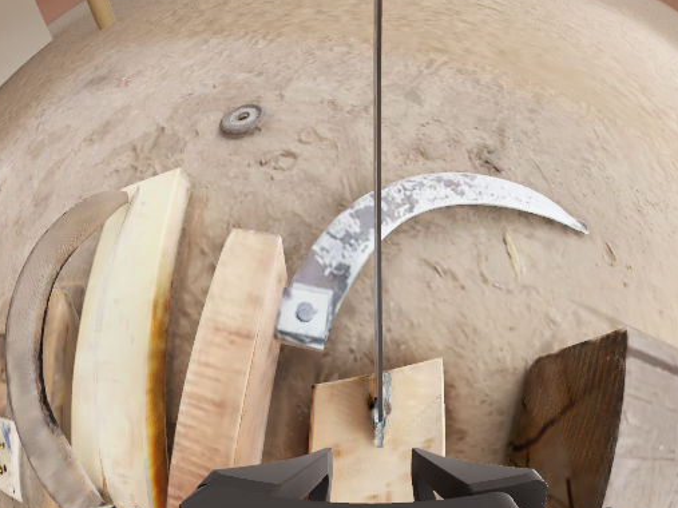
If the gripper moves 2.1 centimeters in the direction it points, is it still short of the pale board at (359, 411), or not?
Yes.

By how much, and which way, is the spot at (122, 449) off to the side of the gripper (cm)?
17.1 to the left

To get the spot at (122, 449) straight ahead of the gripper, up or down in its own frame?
down

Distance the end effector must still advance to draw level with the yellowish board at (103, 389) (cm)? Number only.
4.3

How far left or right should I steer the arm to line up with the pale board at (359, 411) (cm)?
0.7 to the left

